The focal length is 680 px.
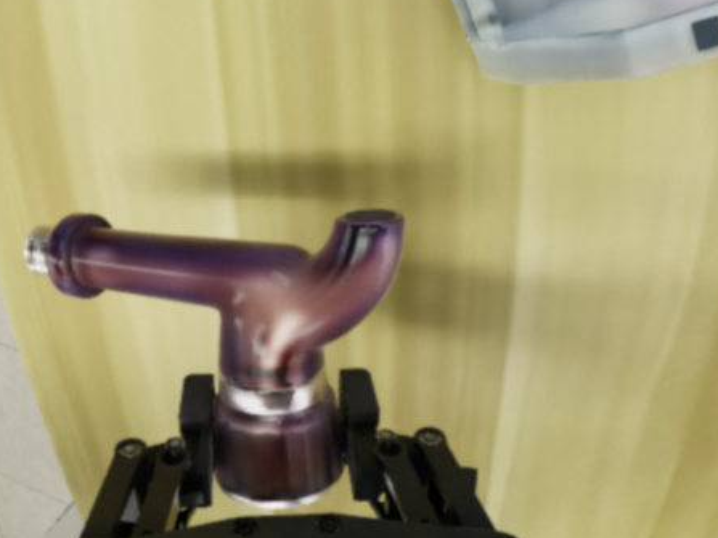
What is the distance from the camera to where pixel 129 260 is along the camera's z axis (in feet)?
0.54

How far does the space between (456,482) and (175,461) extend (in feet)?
0.20

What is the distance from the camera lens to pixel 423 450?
152 mm

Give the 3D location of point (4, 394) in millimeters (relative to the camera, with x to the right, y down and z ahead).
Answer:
(-958, 369, 1672)

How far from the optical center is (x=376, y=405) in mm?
165

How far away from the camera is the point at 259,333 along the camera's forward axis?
15.1 cm

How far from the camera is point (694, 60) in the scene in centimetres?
12.5

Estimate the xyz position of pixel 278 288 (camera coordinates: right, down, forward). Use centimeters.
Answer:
(-1.7, 0.4, 14.8)

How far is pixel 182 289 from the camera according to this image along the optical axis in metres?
0.16

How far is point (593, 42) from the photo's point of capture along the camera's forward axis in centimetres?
13.5

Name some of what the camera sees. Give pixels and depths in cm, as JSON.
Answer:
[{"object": "maroon faucet", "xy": [281, 437], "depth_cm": 15.4}]

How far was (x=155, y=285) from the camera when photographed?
16.3 centimetres
